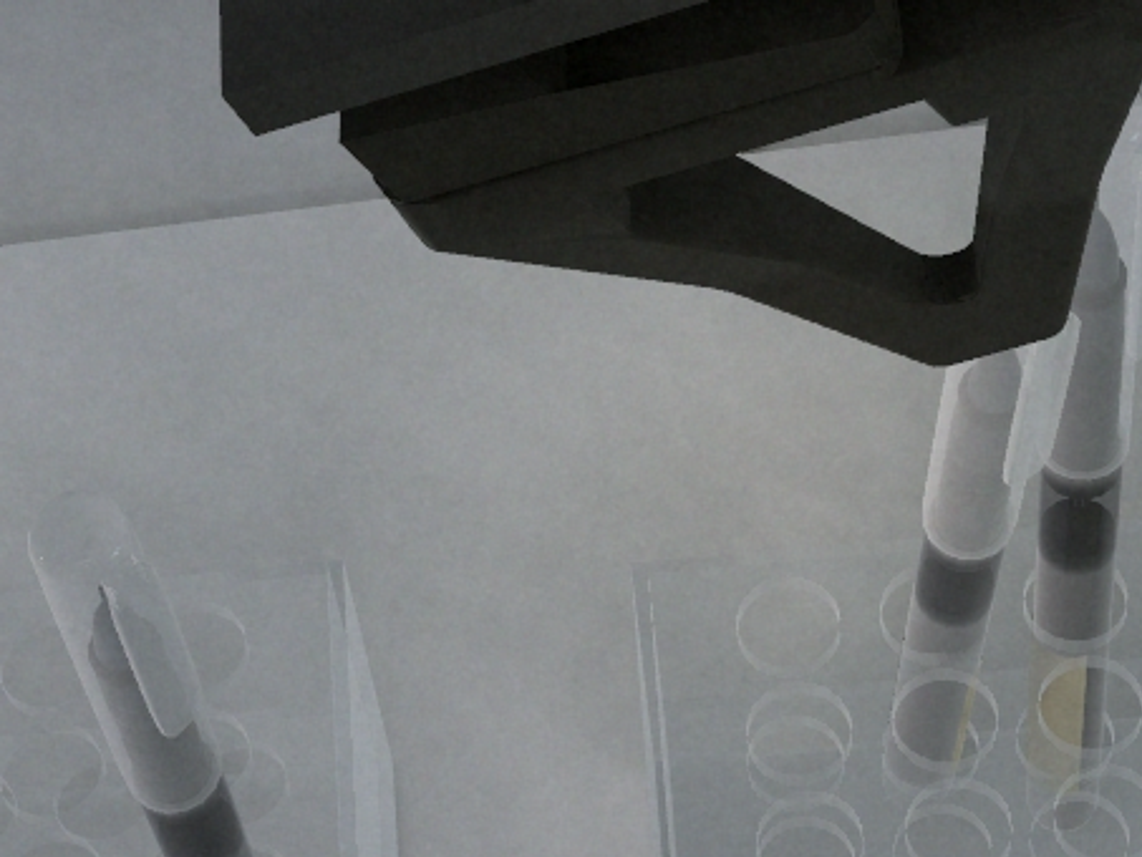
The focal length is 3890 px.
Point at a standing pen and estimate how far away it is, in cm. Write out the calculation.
Pixel: (994, 427)
Edges: (928, 466), (1023, 489)
Size in the image = √((1023 − 928)² + (489 − 466)²) = 98 px
Actual size ≈ 1.1 cm
Depth = focal length × actual size / size in the image = 3890 × 1.1 / 98 = 43.7 cm
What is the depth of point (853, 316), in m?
0.371
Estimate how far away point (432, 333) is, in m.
0.562
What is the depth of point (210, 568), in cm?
54.3
